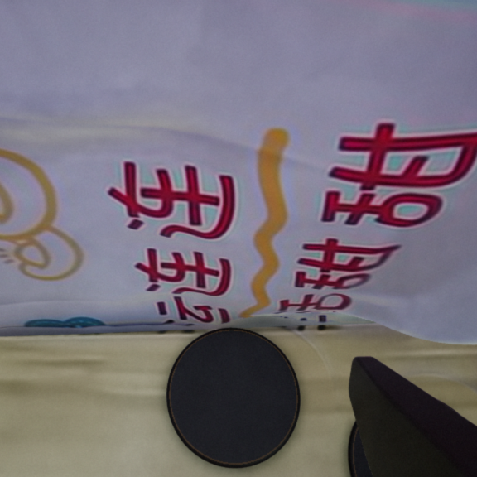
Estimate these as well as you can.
Query: Robot, how far are your fingertips from the spot at pixel [33, 32]? Round it.
Result: approx. 11 cm
Query: Before grasping, in my camera's picture, do I need to go up or down to point straight at the spot at pixel [50, 69]?
Result: up
Query: How much more forward travel do the fingers need to be level with the spot at pixel [50, 69]? Round it.
Result: approx. 7 cm
Query: How far is the spot at pixel [50, 69] displaced sideways from the gripper fingers? Round it.
Result: left by 4 cm
